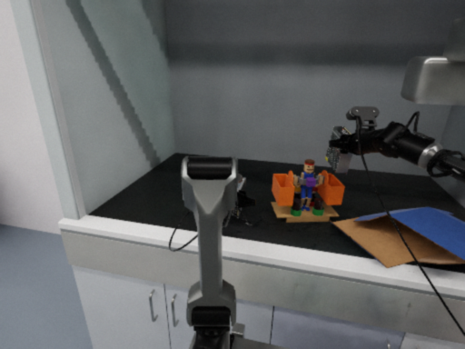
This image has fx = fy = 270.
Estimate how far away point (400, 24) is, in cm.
115.7
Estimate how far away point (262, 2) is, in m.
1.245
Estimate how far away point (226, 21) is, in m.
1.308
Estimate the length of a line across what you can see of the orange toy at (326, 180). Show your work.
Physical size: about 8.7 cm
Opposite edges: (317, 192), (332, 174)
Size in the image = sqrt((332 - 317)^2 + (192 - 174)^2) = 23 px
